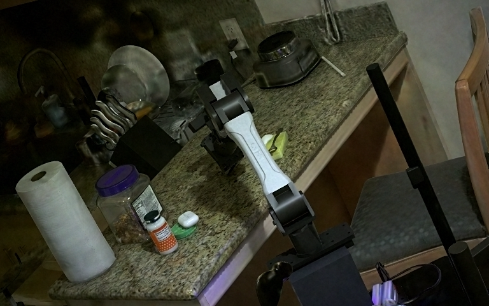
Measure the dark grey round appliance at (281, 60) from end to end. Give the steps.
Real size ≈ 19.8 cm
Opposite edges: (254, 74), (313, 44)
Size in the image = √((313 - 254)² + (74 - 44)²) = 66 px
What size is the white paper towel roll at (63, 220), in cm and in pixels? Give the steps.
Real size ≈ 30.9 cm
Opposite edges: (34, 169), (96, 276)
Size in the image = √((96 - 34)² + (276 - 169)²) = 124 px
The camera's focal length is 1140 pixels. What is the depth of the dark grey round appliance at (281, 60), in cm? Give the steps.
Depth = focal length · real size / size in the image = 1140 · 19.8 / 66 = 342.0 cm
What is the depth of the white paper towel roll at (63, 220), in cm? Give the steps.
Depth = focal length · real size / size in the image = 1140 · 30.9 / 124 = 284.1 cm
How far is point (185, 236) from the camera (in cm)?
281.9
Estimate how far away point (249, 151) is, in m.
2.489
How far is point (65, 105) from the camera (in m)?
4.235
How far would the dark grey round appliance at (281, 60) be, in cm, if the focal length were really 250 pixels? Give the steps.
Depth = focal length · real size / size in the image = 250 · 19.8 / 66 = 75.0 cm
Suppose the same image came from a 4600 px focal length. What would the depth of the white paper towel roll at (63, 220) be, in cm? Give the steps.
Depth = focal length · real size / size in the image = 4600 · 30.9 / 124 = 1146.3 cm
